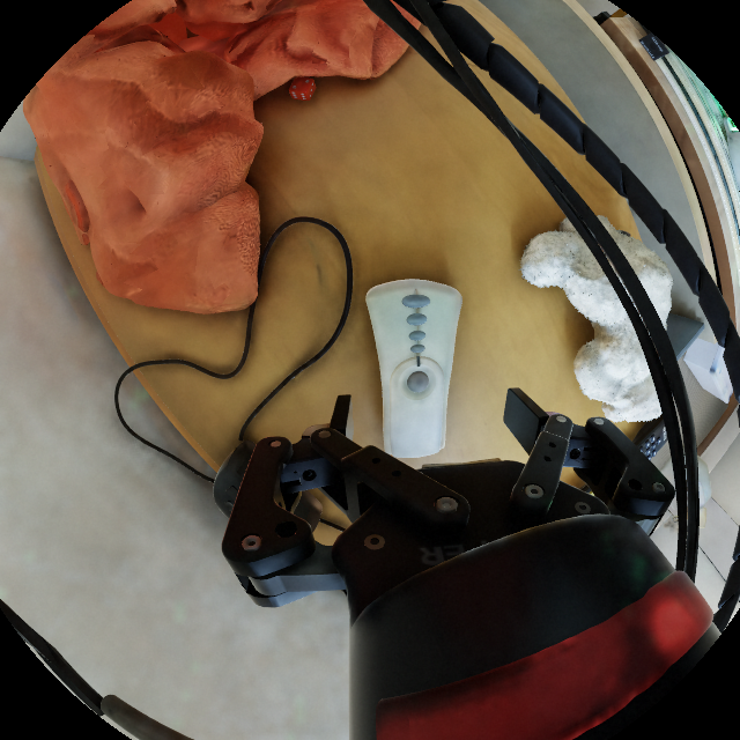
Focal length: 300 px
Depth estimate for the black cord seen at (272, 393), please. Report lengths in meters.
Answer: Looks like 0.228 meters.
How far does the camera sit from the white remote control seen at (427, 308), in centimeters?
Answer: Approximately 18.2 centimeters.
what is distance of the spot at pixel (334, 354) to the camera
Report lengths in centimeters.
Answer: Roughly 22.3 centimeters.
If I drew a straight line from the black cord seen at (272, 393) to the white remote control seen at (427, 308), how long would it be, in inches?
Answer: The distance is about 5.2 inches.
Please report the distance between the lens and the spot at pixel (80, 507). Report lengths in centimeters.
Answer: 13.9 centimeters.
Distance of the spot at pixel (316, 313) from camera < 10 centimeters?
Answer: no
